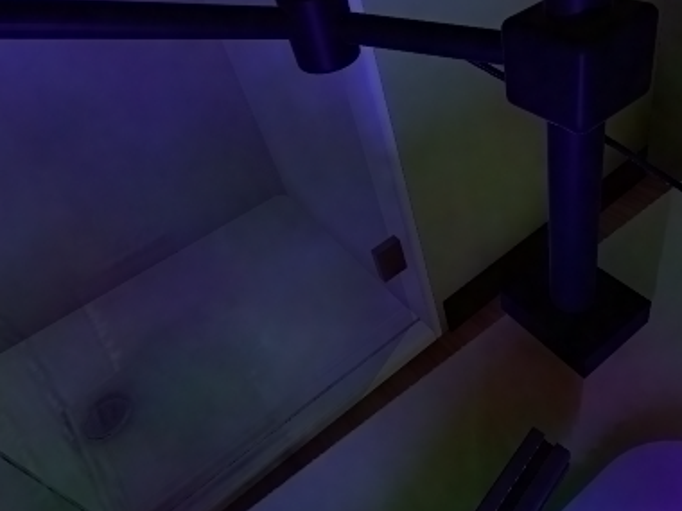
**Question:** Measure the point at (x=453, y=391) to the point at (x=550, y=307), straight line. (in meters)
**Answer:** about 0.093 meters

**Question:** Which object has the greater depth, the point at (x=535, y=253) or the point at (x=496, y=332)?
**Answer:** the point at (x=535, y=253)

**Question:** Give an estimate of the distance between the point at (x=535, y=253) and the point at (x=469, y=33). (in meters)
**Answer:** about 1.205 meters

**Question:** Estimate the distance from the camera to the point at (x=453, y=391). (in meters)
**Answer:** about 0.386 meters

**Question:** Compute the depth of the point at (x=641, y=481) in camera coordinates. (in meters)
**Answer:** about 0.305 meters

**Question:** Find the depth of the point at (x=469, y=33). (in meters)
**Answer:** about 0.264 meters

